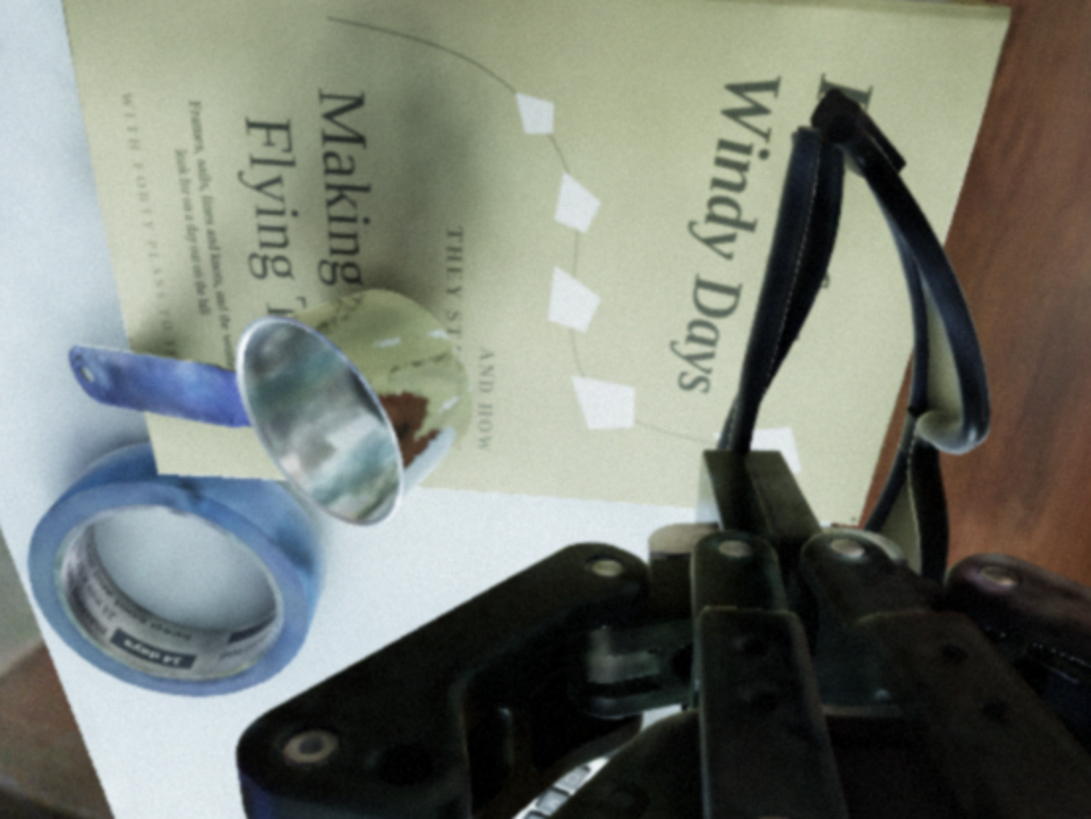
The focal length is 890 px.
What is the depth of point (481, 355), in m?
0.24
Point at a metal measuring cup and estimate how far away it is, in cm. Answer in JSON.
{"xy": [349, 380], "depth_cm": 24.5}
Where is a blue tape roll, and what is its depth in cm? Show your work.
Pixel: (62, 552)
Edge pixels: (33, 532), (314, 615)
Size in pixels = √((314 - 33)² + (615 - 532)²) = 293 px
True size ≈ 9.3 cm
Distance from the camera = focal length · true size / size in pixels = 890 · 9.3 / 293 = 28.2 cm
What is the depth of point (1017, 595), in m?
0.11
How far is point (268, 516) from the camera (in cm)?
29.2
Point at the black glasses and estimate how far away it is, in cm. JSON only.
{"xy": [808, 205], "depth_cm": 13.9}
